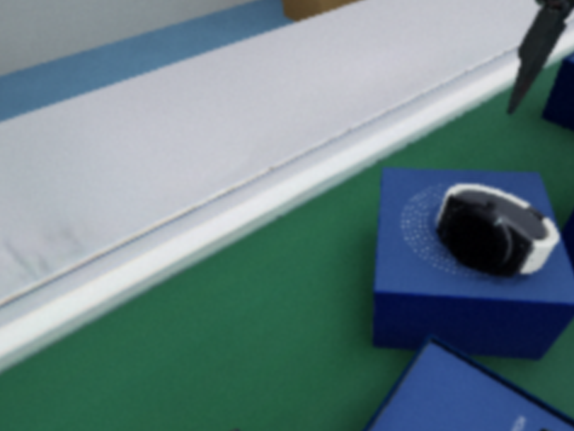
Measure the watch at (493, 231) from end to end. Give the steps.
Real span: about 7.0 cm
Endpoints: (438, 213), (552, 251)
Apparent span = sqrt((552 - 438)^2 + (251 - 213)^2) = 120 px
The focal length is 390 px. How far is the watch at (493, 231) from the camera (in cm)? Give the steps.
Distance from the camera = focal length * real span / apparent span = 390 * 7.0 / 120 = 22.8 cm
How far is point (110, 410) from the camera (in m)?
0.28
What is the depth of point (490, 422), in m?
0.19
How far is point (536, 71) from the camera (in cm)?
24.9
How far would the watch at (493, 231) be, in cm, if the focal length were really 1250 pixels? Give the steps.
Distance from the camera = focal length * real span / apparent span = 1250 * 7.0 / 120 = 72.9 cm
